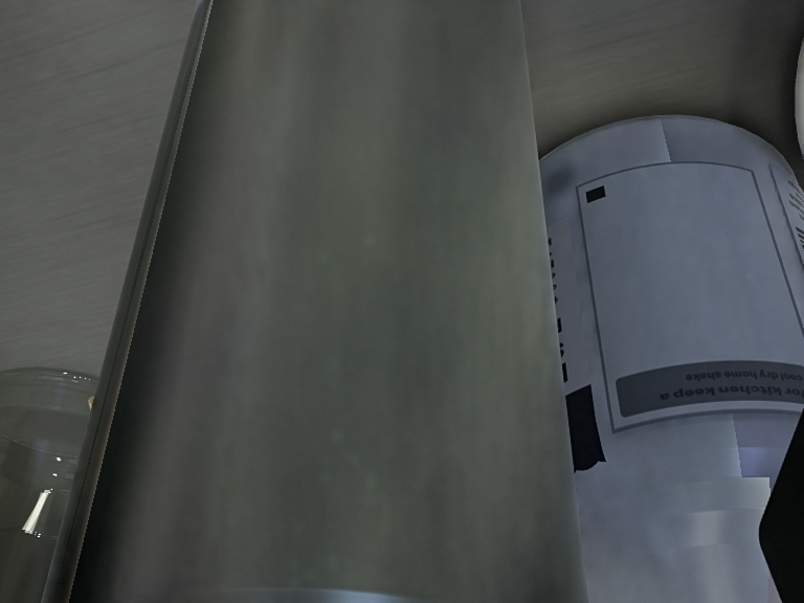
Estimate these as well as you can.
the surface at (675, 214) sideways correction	right by 8.0 cm
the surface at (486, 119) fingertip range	3.5 cm
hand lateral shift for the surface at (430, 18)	right by 0.9 cm
